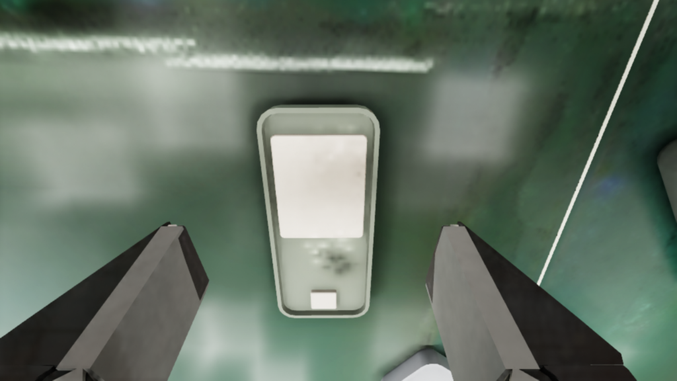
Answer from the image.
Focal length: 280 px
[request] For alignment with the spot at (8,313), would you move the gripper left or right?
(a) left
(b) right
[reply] a
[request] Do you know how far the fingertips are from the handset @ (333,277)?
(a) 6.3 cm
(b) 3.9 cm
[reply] a
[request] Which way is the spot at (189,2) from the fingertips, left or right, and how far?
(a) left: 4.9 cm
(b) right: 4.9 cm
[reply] a
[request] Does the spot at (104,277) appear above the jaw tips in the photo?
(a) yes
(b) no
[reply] b
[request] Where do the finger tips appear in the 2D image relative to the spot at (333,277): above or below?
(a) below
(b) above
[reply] b
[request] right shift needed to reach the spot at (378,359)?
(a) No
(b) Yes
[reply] b
